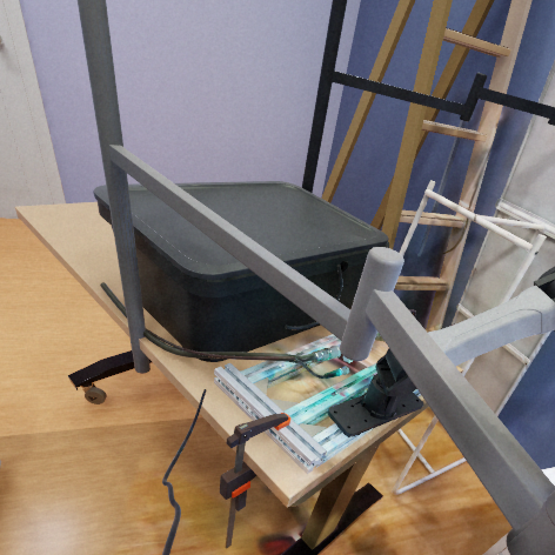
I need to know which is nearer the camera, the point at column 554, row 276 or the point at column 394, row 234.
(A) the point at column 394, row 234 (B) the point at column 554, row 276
(B) the point at column 554, row 276

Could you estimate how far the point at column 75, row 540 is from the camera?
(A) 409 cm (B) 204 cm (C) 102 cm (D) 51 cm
(C) 102 cm

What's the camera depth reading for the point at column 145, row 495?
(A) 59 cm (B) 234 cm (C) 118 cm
(C) 118 cm

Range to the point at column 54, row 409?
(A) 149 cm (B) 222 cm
(A) 149 cm

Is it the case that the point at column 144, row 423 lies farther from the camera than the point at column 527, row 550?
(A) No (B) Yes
(B) Yes

